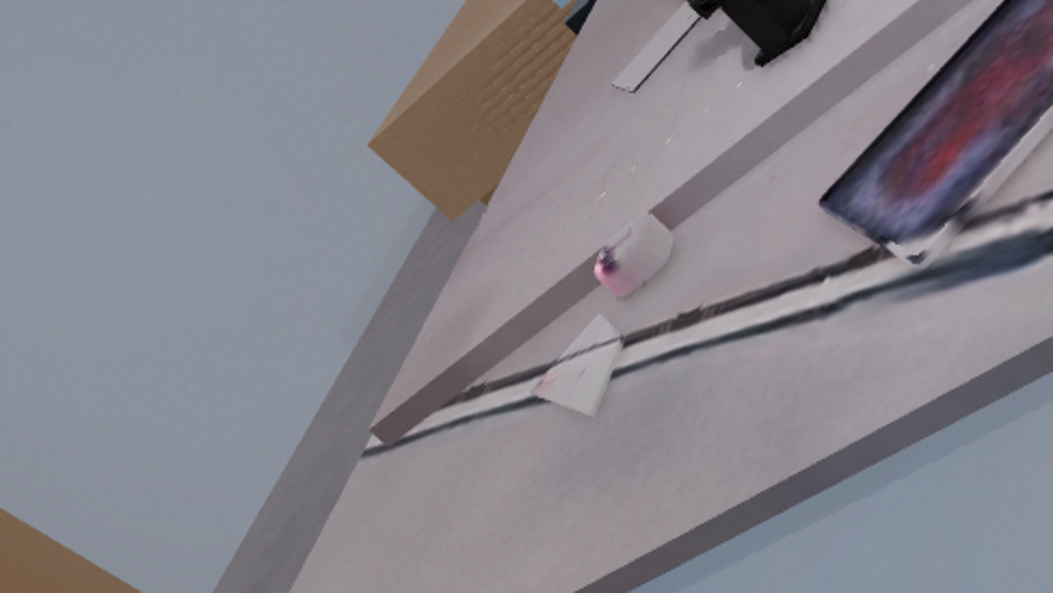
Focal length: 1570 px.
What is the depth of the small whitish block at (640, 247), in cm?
127.4
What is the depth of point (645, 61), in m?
1.694
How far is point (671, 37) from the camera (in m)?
1.681
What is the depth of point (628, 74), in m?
1.713
